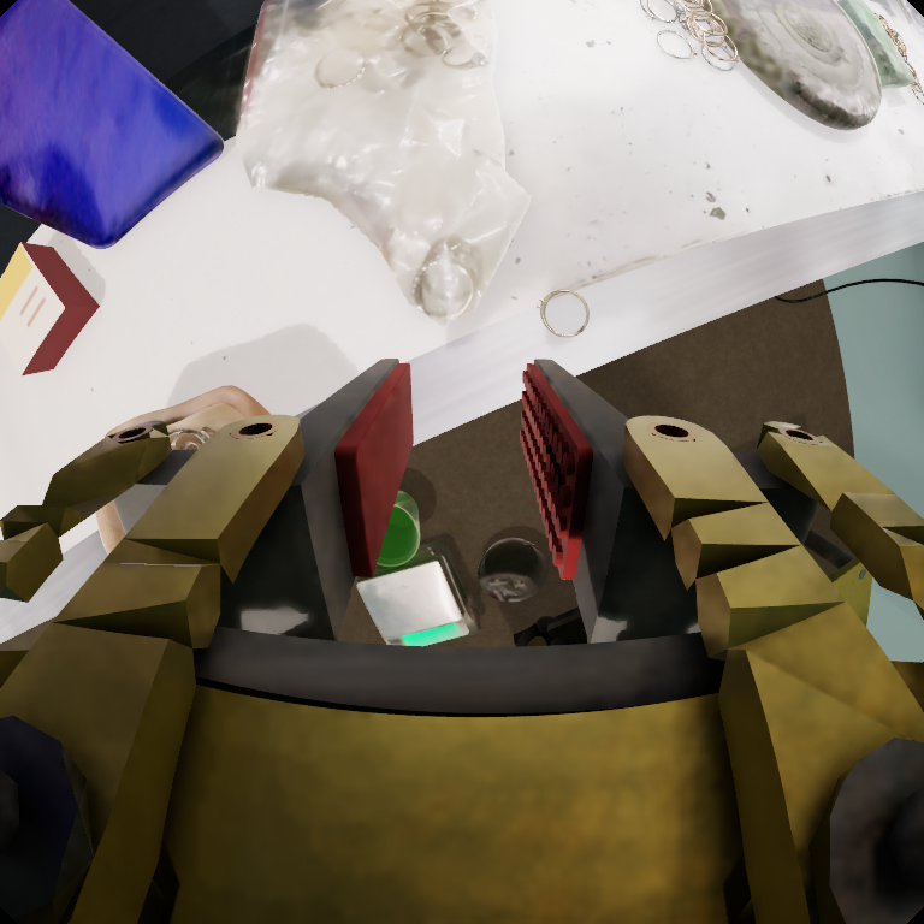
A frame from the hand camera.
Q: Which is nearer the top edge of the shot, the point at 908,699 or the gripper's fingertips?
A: The gripper's fingertips.
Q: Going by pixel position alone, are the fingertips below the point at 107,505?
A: No.
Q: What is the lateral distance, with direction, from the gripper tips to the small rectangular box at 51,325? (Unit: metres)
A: Left: 0.189 metres.
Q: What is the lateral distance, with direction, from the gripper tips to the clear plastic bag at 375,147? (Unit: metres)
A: Left: 0.034 metres.
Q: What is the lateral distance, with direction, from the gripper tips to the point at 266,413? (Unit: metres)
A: Left: 0.061 metres.
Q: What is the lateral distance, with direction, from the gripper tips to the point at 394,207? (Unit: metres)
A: Left: 0.027 metres.
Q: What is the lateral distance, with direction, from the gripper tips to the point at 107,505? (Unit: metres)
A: Left: 0.142 metres.
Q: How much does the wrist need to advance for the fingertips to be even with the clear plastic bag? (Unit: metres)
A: 0.065 metres.
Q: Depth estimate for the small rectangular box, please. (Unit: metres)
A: 0.133 metres.
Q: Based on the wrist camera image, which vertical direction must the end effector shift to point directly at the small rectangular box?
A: Up.
